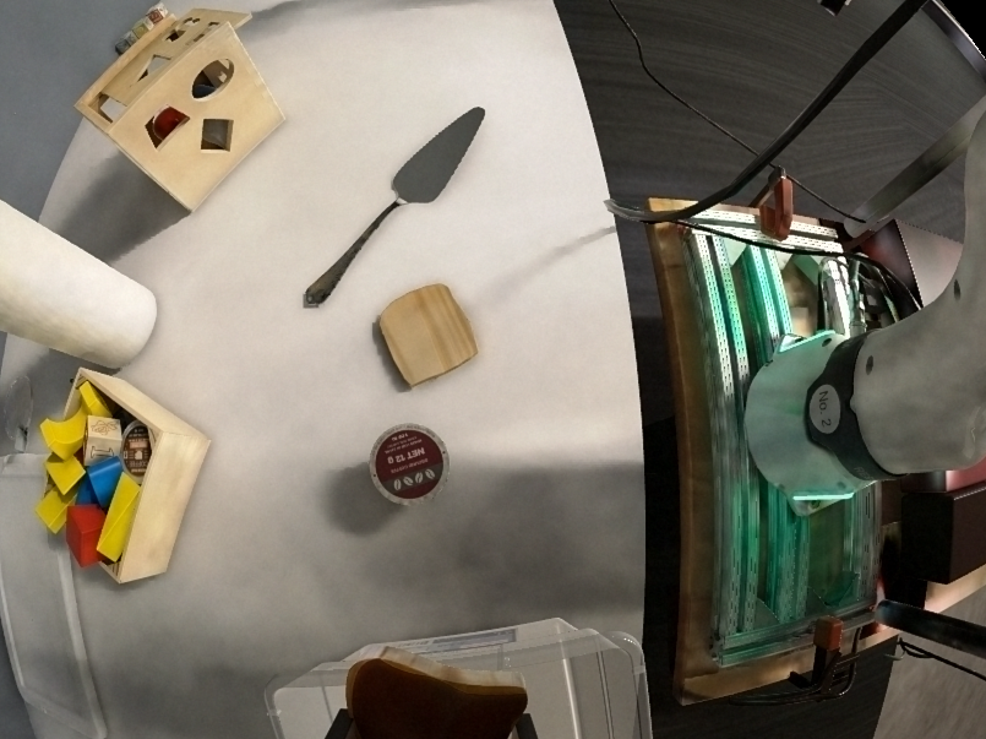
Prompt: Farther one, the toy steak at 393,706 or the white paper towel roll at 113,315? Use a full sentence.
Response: Measured from the camera, the farther of the toy steak at 393,706 and the white paper towel roll at 113,315 is the white paper towel roll.

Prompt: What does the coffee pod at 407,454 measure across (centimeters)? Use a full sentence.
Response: The estimated width of the coffee pod at 407,454 is 5.0 centimeters.

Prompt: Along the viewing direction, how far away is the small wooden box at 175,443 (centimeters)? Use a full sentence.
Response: The distance between the lens and the small wooden box at 175,443 is 28.0 centimeters.

